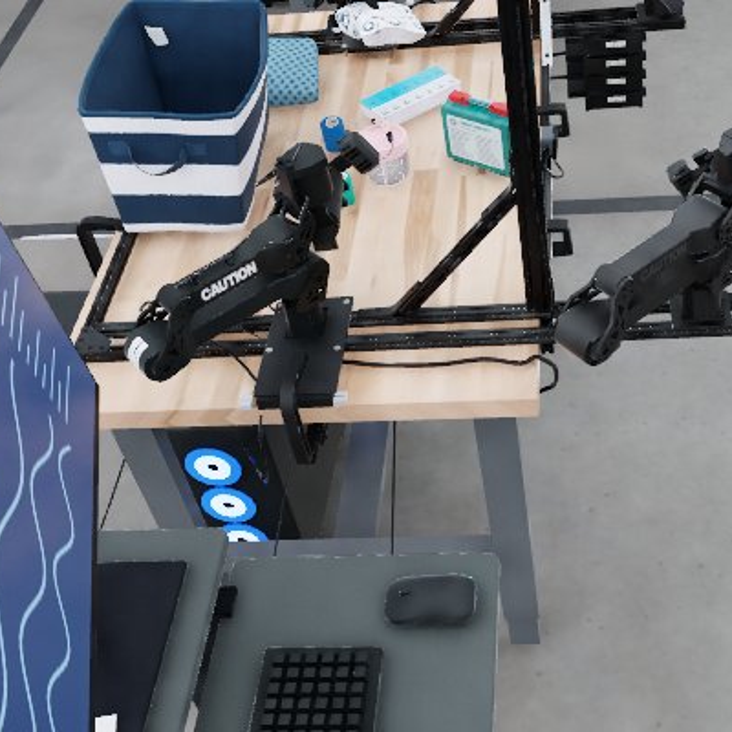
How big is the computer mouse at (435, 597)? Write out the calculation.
Real size ≈ 11.1 cm
Endpoints: (384, 600), (475, 596)
Size in pixels = sqrt((475 - 384)^2 + (600 - 596)^2) = 91 px
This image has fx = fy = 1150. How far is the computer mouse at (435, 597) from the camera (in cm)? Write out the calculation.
Distance = focal length * real size / size in pixels = 1150 * 11.1 / 91 = 140.3 cm
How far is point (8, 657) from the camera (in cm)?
93.5
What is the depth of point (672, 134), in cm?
356.2
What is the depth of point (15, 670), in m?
0.94
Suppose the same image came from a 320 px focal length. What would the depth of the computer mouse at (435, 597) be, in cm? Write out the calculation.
Distance = focal length * real size / size in pixels = 320 * 11.1 / 91 = 39.0 cm
